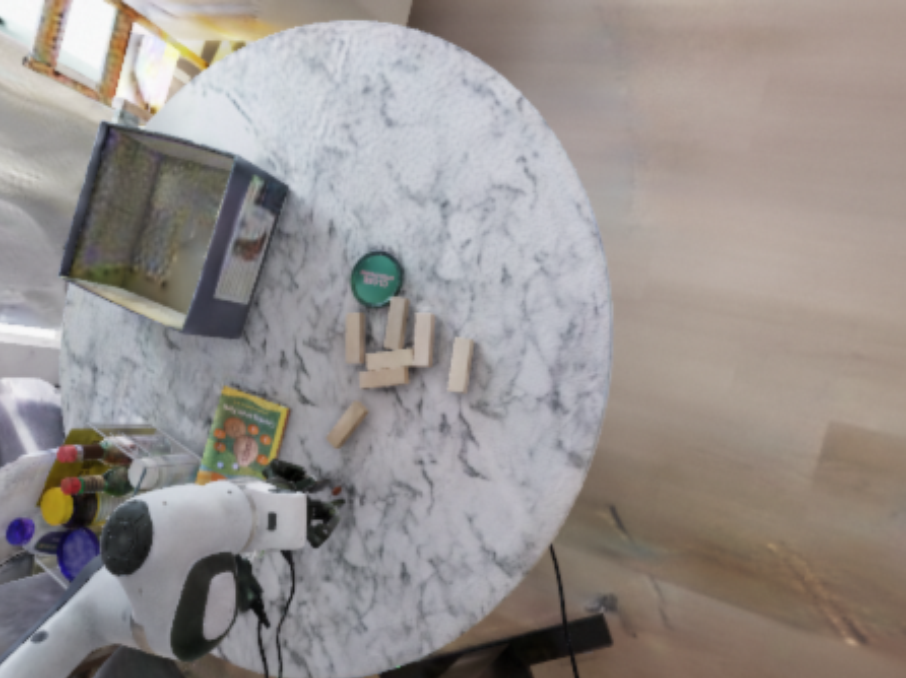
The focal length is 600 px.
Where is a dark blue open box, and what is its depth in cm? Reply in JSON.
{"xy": [151, 201], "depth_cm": 108.7}
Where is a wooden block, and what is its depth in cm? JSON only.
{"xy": [427, 329], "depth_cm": 85.0}
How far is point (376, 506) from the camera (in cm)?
88.5
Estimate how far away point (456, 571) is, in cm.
83.3
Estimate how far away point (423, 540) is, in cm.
85.4
